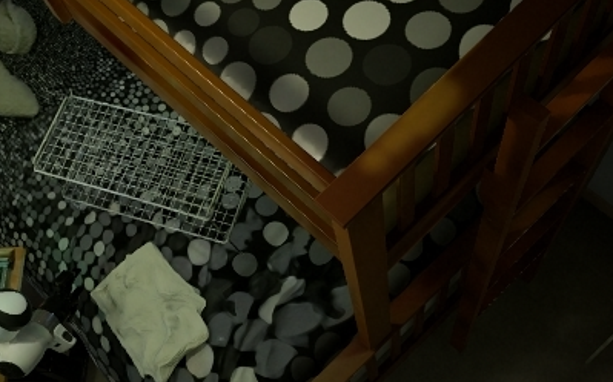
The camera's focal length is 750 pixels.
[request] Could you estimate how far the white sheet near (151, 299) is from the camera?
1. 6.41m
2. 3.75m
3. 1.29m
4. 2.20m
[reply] 4.
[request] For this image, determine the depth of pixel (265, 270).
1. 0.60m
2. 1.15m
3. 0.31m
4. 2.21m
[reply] 4.
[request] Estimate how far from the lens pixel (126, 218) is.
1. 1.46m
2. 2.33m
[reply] 2.
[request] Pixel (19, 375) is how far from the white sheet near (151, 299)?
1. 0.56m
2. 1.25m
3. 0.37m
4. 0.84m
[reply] 1.
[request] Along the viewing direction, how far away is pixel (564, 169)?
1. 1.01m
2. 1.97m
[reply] 2.
